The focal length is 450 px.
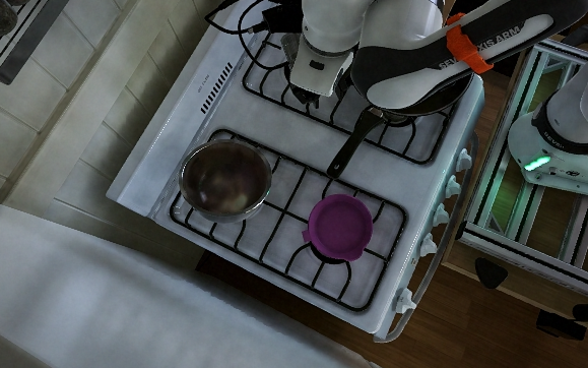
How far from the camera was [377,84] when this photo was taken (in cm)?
51.9

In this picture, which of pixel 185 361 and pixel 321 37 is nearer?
pixel 185 361

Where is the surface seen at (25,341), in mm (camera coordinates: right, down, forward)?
(-119, 70, 201)

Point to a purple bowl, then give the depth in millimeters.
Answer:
(344,235), 900 millimeters

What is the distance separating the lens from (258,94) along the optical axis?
1.028 metres

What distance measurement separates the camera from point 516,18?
41.5cm

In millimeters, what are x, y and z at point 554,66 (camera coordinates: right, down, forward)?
(588, -264, 1024)

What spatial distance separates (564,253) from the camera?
907mm

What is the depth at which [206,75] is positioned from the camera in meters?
0.964

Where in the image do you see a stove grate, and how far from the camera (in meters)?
(247, 88), 1.034 meters

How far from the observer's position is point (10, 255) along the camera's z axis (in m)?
0.347

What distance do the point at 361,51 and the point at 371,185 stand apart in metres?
0.460

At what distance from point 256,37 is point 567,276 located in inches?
32.74

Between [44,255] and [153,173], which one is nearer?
[44,255]

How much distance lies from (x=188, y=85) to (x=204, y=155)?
151 millimetres

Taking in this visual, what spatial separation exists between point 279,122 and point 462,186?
1.549 feet

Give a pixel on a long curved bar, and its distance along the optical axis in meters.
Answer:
(456, 212), 1.083 meters

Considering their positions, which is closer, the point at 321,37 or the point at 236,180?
the point at 321,37

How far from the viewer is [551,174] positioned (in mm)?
910

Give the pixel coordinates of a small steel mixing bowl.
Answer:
[231,181]

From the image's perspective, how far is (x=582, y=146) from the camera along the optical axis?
0.813 m
